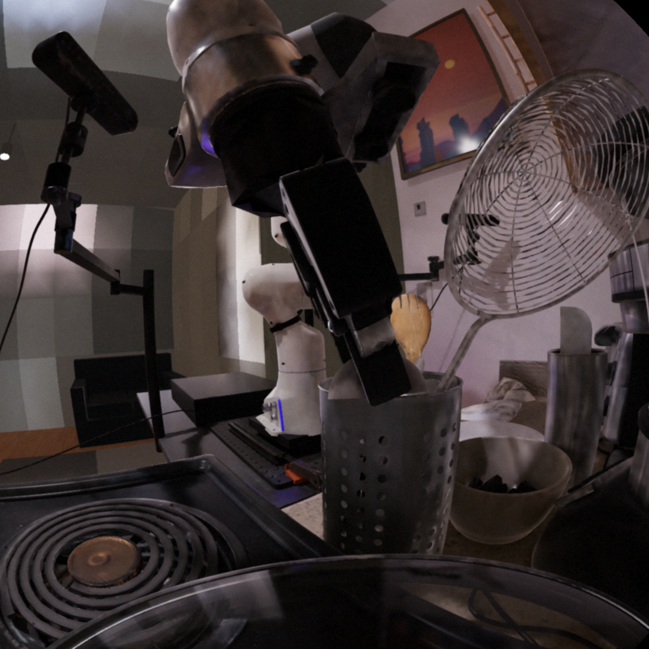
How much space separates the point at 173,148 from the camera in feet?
0.605

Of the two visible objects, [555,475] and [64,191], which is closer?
[64,191]

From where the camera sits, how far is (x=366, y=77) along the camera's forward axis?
0.140 meters

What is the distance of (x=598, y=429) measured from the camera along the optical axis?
0.255 m

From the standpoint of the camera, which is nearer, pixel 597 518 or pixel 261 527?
pixel 597 518

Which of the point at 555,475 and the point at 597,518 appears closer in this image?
the point at 597,518

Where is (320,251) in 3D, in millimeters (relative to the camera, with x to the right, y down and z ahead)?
(-1, -26, 110)

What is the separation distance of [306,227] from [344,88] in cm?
11.7

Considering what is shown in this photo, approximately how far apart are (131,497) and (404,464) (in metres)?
0.294

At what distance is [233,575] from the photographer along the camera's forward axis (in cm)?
14.2

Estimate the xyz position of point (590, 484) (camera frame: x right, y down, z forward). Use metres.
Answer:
(0.216, 0.124, 0.165)

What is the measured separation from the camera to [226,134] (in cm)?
14.6

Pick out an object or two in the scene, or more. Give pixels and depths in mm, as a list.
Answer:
- wire mesh strainer (555, 83): 64 mm
- white spatula (574, 338): 309 mm

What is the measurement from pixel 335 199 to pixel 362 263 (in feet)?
0.084

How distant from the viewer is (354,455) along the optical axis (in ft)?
0.669

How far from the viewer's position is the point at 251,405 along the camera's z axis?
98.3cm

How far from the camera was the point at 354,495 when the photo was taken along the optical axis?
0.669 ft

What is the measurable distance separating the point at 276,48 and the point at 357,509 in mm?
334
